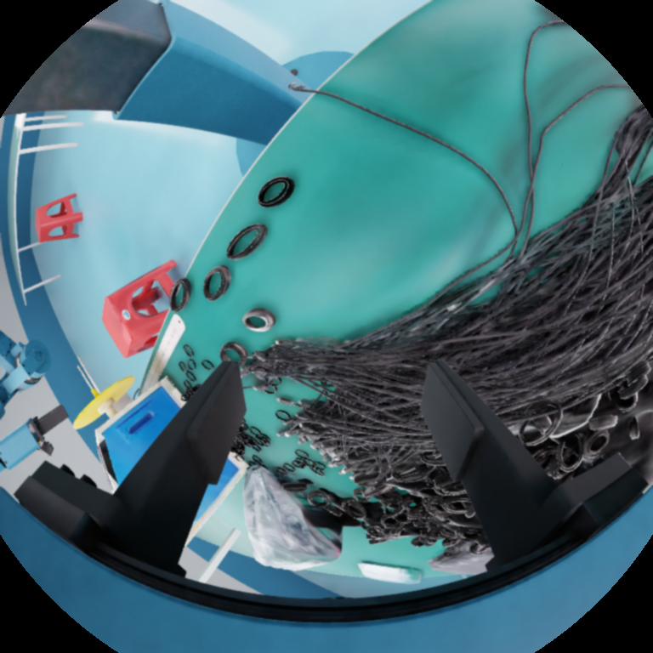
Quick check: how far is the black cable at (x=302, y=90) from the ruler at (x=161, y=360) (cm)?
They're about 59.1 centimeters apart.

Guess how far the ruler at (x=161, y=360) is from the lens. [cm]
Depth: 53.8 centimeters.

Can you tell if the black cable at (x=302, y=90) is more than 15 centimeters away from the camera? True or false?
True.

